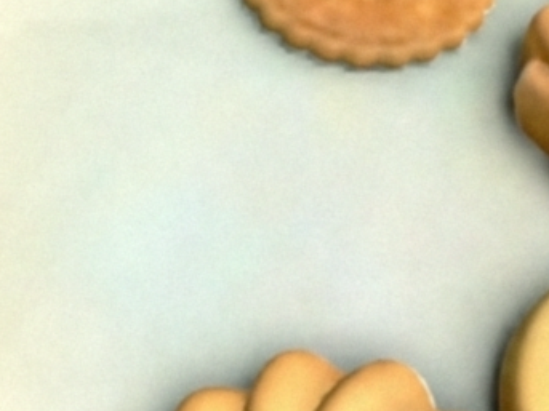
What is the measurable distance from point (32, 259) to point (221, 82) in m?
0.039

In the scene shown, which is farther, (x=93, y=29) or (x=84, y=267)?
(x=93, y=29)

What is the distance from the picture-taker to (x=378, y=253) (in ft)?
0.378

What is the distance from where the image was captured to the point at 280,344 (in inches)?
4.24

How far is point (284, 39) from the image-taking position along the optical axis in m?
0.133

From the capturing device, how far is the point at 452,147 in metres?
0.125

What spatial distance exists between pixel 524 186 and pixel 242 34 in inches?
1.97

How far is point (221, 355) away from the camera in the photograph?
107 millimetres

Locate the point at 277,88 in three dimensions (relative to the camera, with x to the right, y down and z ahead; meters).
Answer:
(0.001, -0.018, 0.130)

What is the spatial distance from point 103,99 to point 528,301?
68 millimetres

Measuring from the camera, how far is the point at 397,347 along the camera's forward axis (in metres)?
0.108

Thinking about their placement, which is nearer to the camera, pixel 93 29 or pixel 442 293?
pixel 442 293

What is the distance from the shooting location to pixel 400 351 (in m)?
0.108

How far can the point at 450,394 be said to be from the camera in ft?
0.344

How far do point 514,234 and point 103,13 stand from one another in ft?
0.239

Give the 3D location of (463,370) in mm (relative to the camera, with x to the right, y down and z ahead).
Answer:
(24, 21, 107)

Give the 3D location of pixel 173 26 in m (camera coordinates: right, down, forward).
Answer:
(-0.016, -0.029, 0.136)

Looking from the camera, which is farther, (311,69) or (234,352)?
(311,69)

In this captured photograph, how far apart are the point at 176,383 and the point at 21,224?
0.031 meters

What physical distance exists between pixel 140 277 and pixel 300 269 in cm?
2.1

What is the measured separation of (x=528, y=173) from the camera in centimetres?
12.3
